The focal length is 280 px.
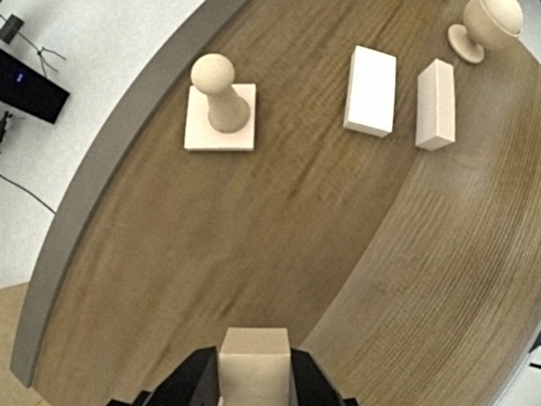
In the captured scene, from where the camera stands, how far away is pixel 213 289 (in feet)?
0.574

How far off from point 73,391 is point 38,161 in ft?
3.817

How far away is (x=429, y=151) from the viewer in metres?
0.179

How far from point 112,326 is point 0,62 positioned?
0.977m

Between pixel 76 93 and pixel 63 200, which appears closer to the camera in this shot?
pixel 63 200

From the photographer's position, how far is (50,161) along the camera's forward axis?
2.964 feet

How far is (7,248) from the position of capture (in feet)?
2.907

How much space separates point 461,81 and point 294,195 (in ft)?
0.584

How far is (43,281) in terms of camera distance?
167 mm

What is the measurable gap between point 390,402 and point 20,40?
6.736 ft

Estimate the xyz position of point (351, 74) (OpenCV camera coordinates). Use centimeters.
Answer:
(5.7, -9.1, 17.6)

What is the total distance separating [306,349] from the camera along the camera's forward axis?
0.568 ft

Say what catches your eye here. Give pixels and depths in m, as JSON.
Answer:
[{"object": "wooden cup", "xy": [471, 45], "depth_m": 0.172}, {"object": "flat white block", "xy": [378, 121], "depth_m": 0.165}, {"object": "computer", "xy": [29, 90], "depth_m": 0.681}, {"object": "wooden block", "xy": [430, 79], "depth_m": 0.161}, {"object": "cream ovoid", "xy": [507, 19], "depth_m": 0.116}, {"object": "wooden pawn", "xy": [223, 94], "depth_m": 0.127}]

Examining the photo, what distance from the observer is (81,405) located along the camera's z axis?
16.9 centimetres

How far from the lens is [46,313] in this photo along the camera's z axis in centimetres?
16.6

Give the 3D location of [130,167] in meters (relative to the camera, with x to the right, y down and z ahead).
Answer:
(-0.099, -0.025, 0.178)

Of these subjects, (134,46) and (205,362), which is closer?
(205,362)

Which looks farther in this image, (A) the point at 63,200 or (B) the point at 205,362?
(A) the point at 63,200
